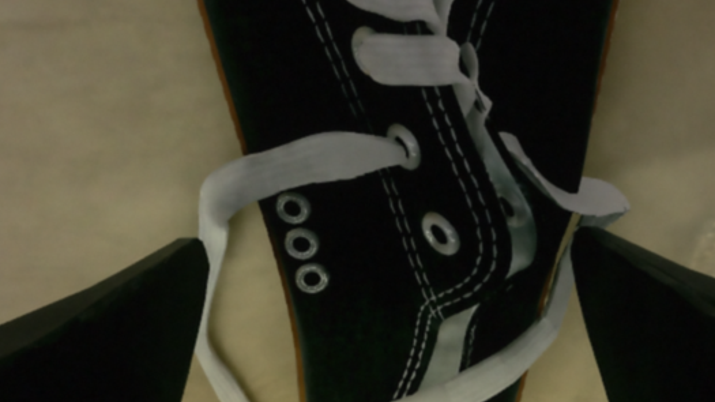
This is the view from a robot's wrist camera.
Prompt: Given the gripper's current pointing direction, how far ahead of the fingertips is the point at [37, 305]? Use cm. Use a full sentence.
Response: Only counting the approach direction, the point at [37, 305] is forward of the fingertip plane by 0.8 centimeters.

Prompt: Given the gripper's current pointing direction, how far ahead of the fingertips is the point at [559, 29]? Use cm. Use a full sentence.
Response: Only counting the approach direction, the point at [559, 29] is forward of the fingertip plane by 1.2 centimeters.

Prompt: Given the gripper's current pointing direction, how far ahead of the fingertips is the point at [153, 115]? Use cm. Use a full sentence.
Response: Only counting the approach direction, the point at [153, 115] is forward of the fingertip plane by 3.0 centimeters.

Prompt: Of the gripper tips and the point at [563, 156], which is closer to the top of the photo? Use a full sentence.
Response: The point at [563, 156] is nearer the top of the photo than the gripper tips.

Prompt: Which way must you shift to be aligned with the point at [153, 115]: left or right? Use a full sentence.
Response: To center on the point at [153, 115], the arm must translate left.

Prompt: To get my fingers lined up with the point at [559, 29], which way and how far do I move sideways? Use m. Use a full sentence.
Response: The sideways correction needed to align the end effector with the point at [559, 29] is 0.033 meters to the right.

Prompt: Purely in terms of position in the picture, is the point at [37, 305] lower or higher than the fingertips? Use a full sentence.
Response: The point at [37, 305] is lower in the picture.

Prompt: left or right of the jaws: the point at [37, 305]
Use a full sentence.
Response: Relative to my fingers, the point at [37, 305] is on my left.

